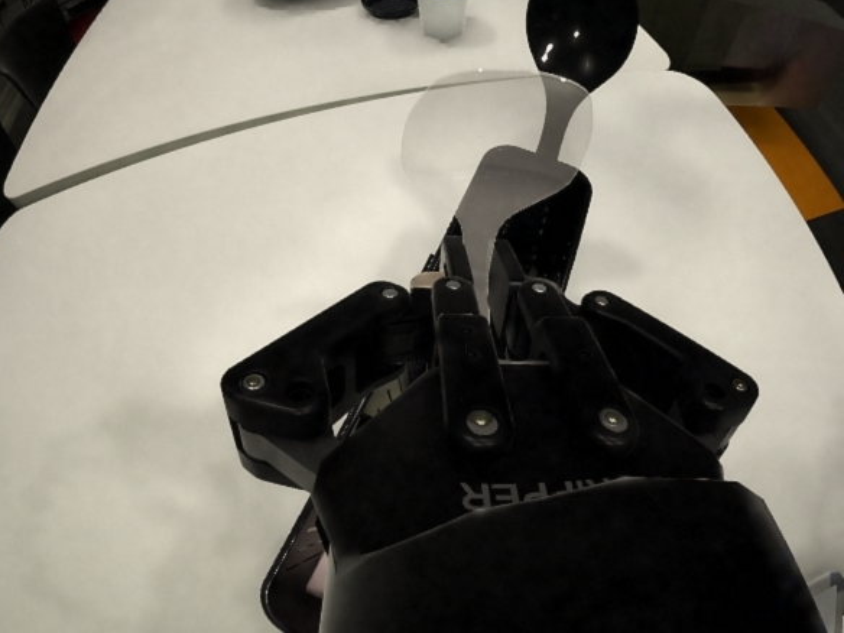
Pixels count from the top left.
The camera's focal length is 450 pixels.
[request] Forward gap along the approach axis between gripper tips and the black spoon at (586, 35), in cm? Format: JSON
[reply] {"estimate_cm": 8.7}
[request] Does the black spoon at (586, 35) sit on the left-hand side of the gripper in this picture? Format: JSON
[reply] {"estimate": false}
